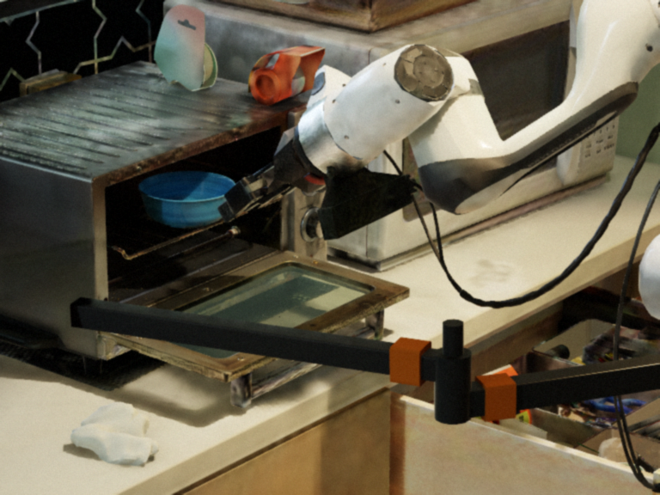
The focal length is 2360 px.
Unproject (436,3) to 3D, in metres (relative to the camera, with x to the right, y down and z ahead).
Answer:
(0.142, -0.322, 3.129)

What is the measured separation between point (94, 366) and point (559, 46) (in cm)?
88.0

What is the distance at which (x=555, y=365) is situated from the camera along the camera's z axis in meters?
3.211

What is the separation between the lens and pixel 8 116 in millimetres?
2871

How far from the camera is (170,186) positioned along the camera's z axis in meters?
2.868

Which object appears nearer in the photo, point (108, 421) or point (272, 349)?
point (272, 349)

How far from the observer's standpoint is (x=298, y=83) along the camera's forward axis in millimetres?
2934

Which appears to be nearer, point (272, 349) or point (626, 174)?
point (272, 349)

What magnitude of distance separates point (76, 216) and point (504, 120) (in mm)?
743

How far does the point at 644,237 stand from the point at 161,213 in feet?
2.571

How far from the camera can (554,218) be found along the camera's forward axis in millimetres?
3288

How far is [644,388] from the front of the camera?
1.809 m

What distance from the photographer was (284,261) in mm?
2925

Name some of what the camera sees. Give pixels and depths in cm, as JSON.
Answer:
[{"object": "orange-red tape dispenser", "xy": [271, 82], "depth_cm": 291.9}, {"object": "blue bowl", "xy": [197, 206], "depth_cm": 277.2}, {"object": "crumpled white paper towel", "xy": [107, 433], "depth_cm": 254.9}, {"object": "oven rack", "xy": [200, 228], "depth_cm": 279.3}]

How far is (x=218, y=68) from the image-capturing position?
10.404 ft

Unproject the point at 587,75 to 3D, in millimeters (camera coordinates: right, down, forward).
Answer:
(278, -186, 2554)

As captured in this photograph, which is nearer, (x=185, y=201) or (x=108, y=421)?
(x=108, y=421)

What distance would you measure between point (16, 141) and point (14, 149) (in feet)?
0.115
